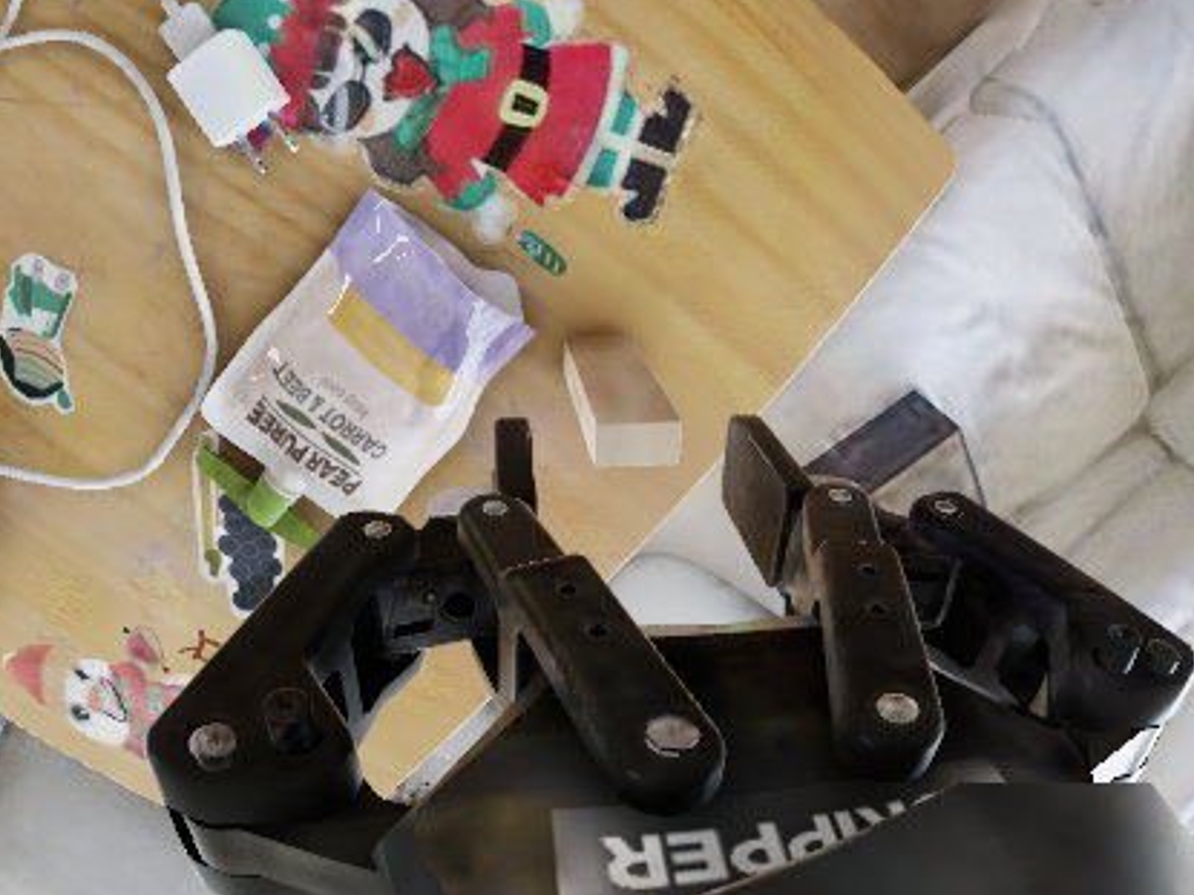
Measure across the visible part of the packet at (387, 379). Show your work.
True size ≈ 7.9 cm
Edge pixels: (285, 297), (459, 437)
Apparent size = sqrt((459 - 285)^2 + (437 - 297)^2) = 223 px
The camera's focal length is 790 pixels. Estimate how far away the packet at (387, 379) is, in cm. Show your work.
Distance from the camera = focal length * true size / apparent size = 790 * 7.9 / 223 = 28.0 cm
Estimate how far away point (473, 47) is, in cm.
24.3
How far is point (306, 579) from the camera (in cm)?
10.4
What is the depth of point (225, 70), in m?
0.216
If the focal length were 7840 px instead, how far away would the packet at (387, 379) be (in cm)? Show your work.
Distance from the camera = focal length * true size / apparent size = 7840 * 7.9 / 223 = 277.7 cm
